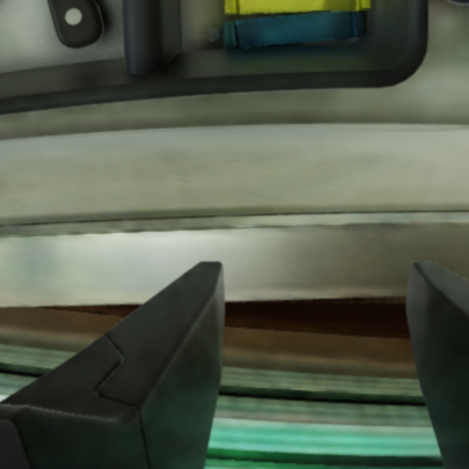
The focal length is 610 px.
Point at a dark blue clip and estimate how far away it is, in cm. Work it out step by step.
Location: (319, 31)
Edges: (223, 34), (362, 23)
Span in pixels = √((362 − 223)² + (34 − 23)²) = 139 px
Actual span ≈ 6.1 cm
Distance from the camera = focal length × actual span / span in pixels = 610 × 6.1 / 139 = 26.8 cm
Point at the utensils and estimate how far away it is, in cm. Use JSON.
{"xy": [78, 31], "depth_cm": 24.3}
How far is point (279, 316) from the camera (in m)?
0.281
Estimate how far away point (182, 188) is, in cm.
17.8
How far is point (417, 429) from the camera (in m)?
0.221
